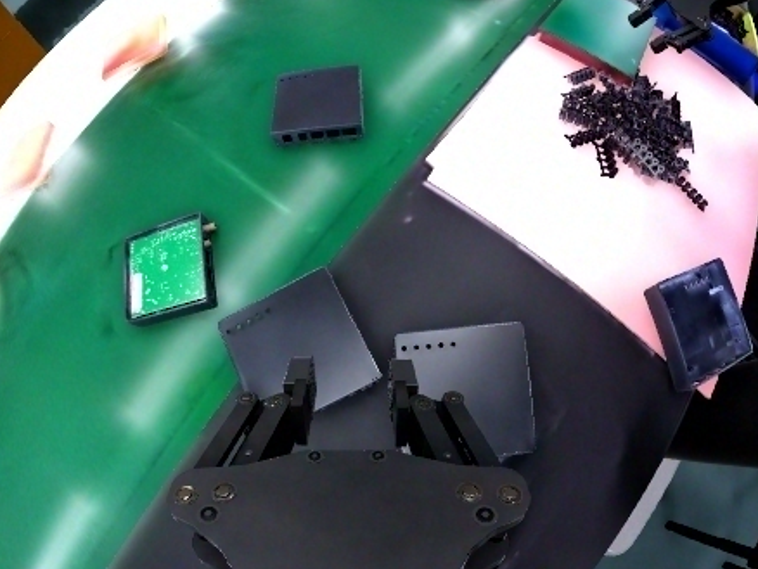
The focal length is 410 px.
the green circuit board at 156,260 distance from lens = 430 mm.
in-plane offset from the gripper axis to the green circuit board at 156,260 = 233 mm left and 50 mm down.
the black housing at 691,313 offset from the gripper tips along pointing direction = 162 mm.
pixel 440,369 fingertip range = 179 mm.
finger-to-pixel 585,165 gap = 384 mm.
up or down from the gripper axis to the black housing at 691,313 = Down.
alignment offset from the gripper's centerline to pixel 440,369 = 68 mm right and 95 mm down.
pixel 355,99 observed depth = 451 mm.
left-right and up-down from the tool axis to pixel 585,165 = 252 mm right and 63 mm up.
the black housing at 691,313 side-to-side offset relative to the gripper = 352 mm right.
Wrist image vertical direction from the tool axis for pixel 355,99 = Up.
